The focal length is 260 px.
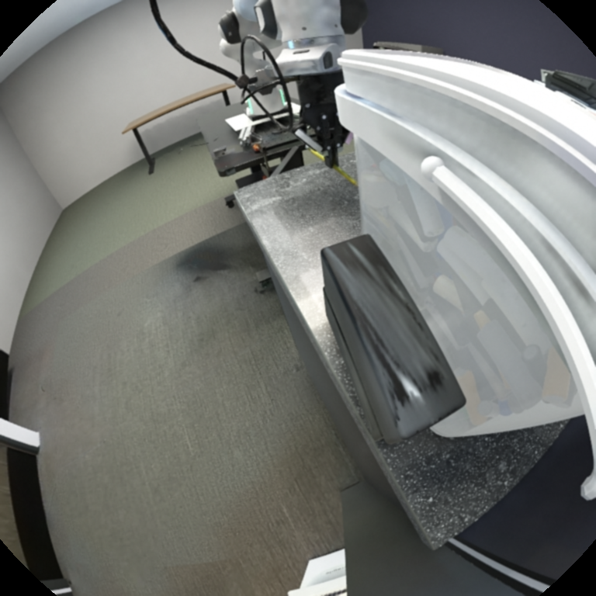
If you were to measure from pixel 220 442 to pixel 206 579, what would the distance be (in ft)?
2.260

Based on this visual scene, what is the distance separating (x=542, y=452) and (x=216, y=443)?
3.737 ft

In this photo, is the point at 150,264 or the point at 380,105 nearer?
the point at 380,105

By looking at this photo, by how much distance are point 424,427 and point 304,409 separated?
1008 mm

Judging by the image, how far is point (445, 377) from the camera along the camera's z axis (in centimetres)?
13.2

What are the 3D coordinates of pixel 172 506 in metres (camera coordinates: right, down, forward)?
(-0.559, 0.930, 0.826)

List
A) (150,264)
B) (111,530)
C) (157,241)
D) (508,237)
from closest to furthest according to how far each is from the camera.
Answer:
(508,237) → (111,530) → (150,264) → (157,241)

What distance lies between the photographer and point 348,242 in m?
0.201

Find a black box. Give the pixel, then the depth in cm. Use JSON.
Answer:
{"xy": [361, 283], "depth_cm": 17.8}

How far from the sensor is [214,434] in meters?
1.019

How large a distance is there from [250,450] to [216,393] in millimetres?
313

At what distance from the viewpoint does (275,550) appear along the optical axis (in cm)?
69.8

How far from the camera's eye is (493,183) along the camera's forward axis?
58 mm

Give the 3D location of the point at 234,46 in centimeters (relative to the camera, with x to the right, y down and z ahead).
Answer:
(-23.7, -94.2, 65.1)

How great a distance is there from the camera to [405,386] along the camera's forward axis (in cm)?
13.4

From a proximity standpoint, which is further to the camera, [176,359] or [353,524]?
[176,359]

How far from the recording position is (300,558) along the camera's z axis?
0.669 meters

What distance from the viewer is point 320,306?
1.007ft
